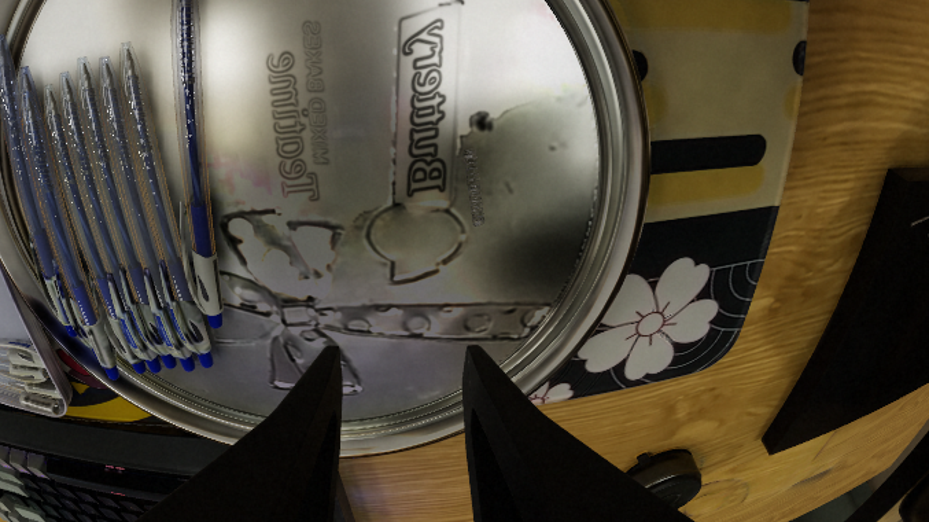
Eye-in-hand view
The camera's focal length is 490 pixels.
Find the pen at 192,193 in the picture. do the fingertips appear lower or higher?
lower
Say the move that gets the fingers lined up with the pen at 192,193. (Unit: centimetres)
left by 6.9 cm, up by 1.9 cm
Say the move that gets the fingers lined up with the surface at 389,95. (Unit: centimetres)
left by 0.4 cm, up by 4.7 cm
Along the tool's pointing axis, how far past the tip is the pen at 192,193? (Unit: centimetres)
5.6 cm
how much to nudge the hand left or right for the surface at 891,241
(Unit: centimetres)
right by 25.9 cm
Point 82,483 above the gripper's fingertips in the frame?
no
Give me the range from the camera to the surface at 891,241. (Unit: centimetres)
16.0 cm
